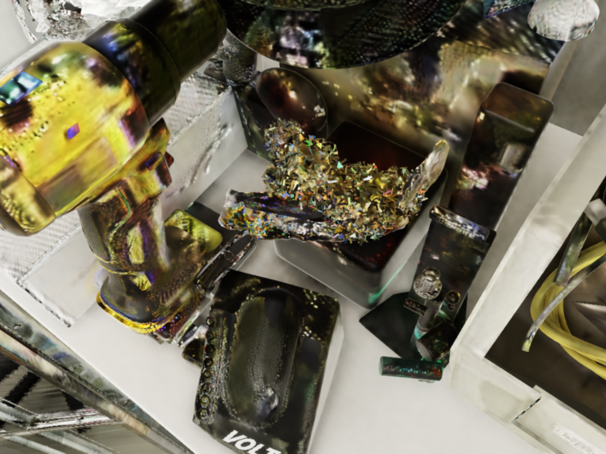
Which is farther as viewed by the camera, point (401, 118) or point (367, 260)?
point (401, 118)

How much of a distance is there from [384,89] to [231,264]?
0.17 metres

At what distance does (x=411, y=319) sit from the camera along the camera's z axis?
39.3 centimetres

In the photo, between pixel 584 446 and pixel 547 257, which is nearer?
pixel 547 257

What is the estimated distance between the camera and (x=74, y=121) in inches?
8.91

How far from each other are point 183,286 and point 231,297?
6.1 centimetres

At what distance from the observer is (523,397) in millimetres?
284

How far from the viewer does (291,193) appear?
0.35 meters

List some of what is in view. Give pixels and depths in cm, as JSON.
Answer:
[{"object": "gold tinsel", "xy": [273, 219], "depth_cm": 32.9}, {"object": "cable tray", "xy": [579, 186], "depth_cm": 24.9}, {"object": "black cable", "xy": [605, 222], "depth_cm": 27.0}, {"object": "yellow cable", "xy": [552, 328], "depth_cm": 31.2}]

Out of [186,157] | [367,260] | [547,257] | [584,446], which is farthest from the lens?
[186,157]

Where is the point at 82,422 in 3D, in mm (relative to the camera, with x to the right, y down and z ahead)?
(-382, 339, 888)

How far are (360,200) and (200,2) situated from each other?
13.9 cm

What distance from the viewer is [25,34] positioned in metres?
0.46

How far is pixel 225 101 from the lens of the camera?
1.395 feet

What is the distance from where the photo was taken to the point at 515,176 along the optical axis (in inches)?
12.42

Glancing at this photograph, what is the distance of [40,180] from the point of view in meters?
0.22

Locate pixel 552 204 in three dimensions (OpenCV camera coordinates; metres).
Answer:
(0.121, -0.011, 0.245)

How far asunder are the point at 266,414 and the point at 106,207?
170 mm
